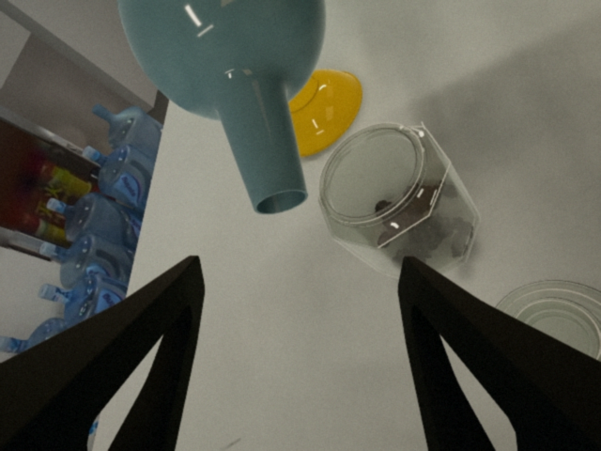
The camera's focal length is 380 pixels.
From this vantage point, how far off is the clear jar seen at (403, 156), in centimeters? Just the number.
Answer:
37.8
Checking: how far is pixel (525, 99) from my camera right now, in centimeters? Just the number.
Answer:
39.5
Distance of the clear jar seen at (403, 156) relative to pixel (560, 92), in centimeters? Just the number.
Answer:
16.5
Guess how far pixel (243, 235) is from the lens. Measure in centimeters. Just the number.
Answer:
56.7
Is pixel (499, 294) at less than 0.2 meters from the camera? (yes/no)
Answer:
no
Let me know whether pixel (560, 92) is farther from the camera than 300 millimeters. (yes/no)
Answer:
yes
